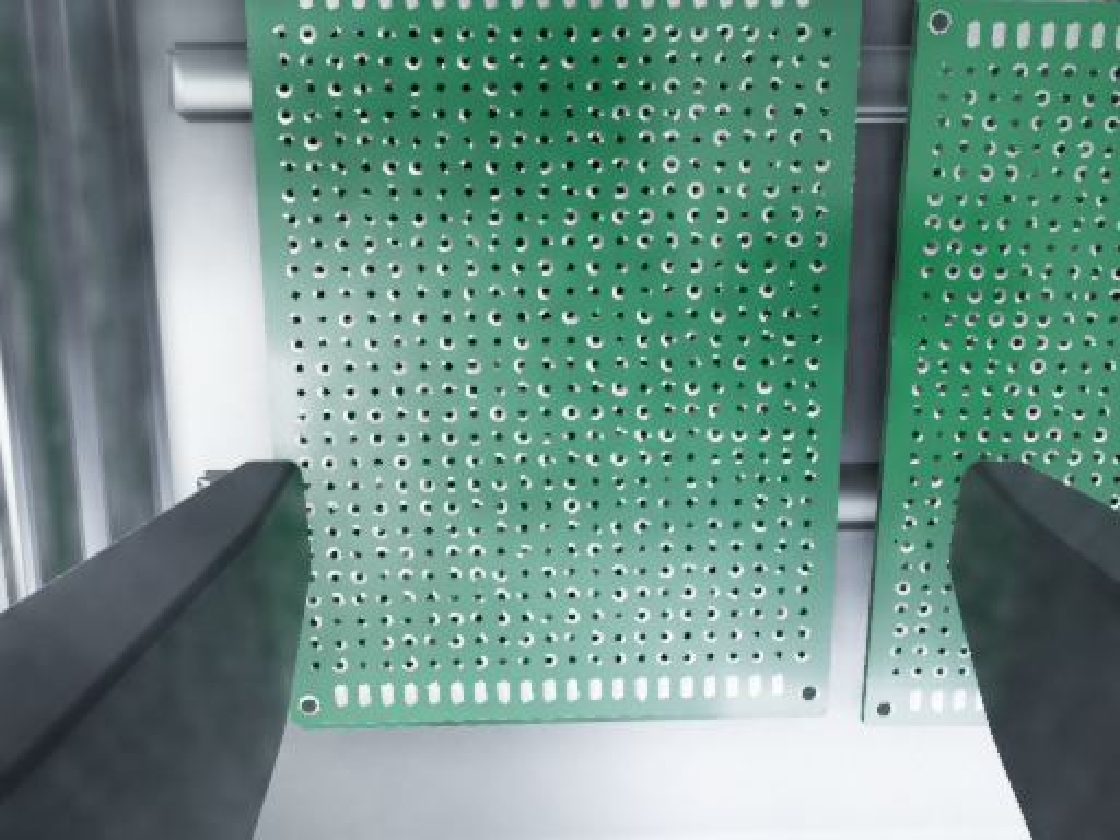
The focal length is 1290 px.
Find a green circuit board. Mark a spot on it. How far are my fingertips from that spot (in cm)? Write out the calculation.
Where the fingertips would meet: pixel (630, 520), depth ~ 10.4 cm
Green circuit board: pixel (364, 677), depth ~ 14.1 cm
Forward = object depth - fingertip depth = 14.1 - 10.4 = 3.7 cm
Right of the fingertips ~ -2.7 cm
Down from the fingertips ~ 2.0 cm
Distance = sqrt(forward**2 + right**2 + down**2) = sqrt(3.7**2 + (-2.7)**2 + 2.0**2) = 5.0 cm
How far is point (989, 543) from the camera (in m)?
0.095
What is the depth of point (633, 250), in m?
0.131
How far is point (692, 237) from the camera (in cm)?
13.1
